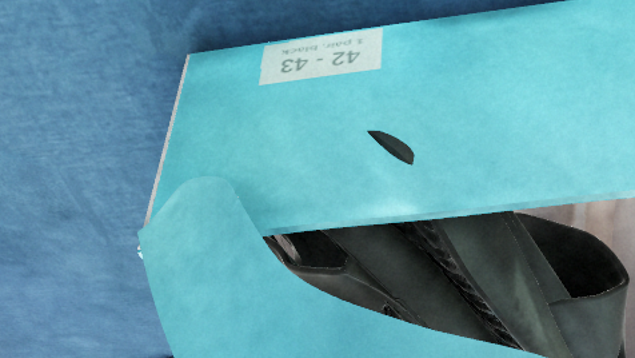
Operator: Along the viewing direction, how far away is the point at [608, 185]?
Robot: About 21.1 cm from the camera.
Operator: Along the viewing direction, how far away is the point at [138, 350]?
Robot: About 50.3 cm from the camera.
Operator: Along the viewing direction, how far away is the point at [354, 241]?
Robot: About 26.2 cm from the camera.
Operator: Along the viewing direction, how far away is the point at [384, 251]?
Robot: About 26.5 cm from the camera.
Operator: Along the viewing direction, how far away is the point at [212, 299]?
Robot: About 20.8 cm from the camera.
